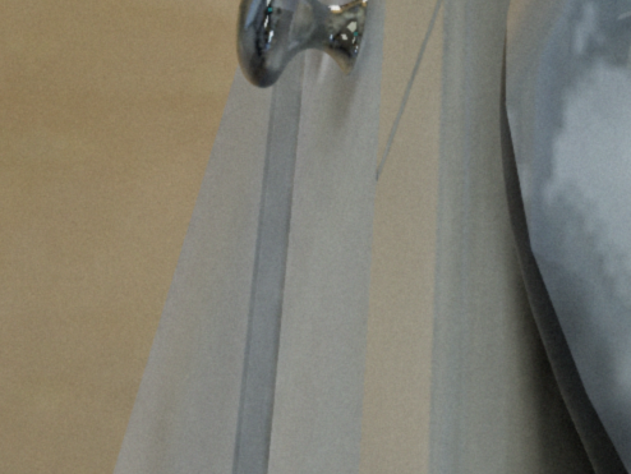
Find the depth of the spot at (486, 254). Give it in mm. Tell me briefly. Somewhere near 411 millimetres.
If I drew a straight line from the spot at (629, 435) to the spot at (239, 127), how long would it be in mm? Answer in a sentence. That's roughly 481 millimetres.
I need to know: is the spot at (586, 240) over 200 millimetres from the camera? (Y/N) Y
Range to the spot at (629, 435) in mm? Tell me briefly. About 361 millimetres from the camera.
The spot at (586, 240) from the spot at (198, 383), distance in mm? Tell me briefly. roughly 425 millimetres
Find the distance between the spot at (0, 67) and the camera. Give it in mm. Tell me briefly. Roughly 1808 millimetres.
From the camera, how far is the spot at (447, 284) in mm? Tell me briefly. About 411 millimetres from the camera.
